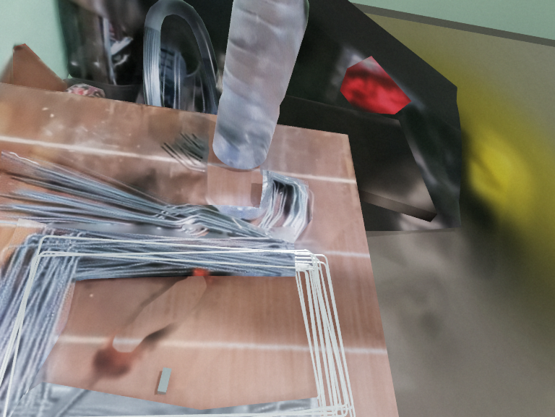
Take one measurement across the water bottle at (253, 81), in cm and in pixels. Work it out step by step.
Real size ≈ 6.8 cm
Endpoints: (222, 77), (287, 86)
Apparent size = √((287 - 222)² + (86 - 77)²) = 66 px
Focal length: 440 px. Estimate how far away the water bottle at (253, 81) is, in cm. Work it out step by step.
Distance = focal length · real size / apparent size = 440 · 6.8 / 66 = 45.3 cm
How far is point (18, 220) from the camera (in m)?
0.42
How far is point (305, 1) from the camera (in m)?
0.39
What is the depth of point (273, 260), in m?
0.46
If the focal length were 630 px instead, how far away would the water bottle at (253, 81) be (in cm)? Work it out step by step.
Distance = focal length · real size / apparent size = 630 · 6.8 / 66 = 64.9 cm
